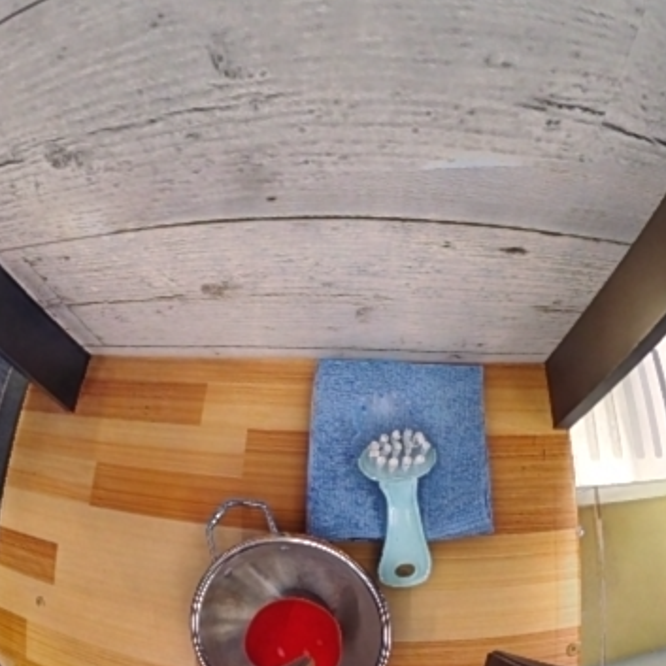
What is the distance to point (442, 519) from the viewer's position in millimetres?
199

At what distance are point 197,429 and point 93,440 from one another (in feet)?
0.258

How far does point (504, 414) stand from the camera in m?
0.235

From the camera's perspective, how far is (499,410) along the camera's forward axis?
23.6 centimetres

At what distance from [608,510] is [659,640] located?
13.9 cm

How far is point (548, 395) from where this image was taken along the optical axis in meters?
0.238

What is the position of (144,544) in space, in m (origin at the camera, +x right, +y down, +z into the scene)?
(-0.114, 0.120, 0.209)

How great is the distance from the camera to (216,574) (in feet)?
0.576

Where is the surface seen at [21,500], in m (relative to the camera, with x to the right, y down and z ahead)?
(-0.224, 0.110, 0.224)

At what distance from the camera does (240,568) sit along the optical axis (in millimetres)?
188

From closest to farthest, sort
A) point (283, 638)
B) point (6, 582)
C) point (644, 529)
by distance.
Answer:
point (283, 638)
point (6, 582)
point (644, 529)

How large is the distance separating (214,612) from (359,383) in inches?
5.95

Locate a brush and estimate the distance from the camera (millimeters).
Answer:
(395, 478), 201 millimeters

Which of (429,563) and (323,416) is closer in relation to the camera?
(429,563)

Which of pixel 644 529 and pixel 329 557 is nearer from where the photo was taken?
pixel 329 557

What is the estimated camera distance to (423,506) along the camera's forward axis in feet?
0.670

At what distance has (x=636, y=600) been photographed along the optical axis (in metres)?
0.237

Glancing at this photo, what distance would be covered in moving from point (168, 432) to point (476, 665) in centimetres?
22.5
